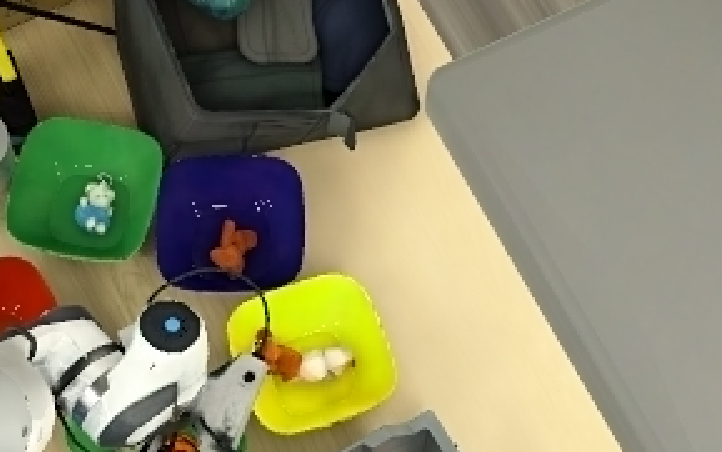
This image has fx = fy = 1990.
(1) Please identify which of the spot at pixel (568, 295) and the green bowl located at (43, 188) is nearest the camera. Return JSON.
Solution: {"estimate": "spot at pixel (568, 295)"}
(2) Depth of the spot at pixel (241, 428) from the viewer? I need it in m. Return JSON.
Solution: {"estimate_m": 2.36}
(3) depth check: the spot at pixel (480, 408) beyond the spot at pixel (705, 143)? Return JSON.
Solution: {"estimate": true}
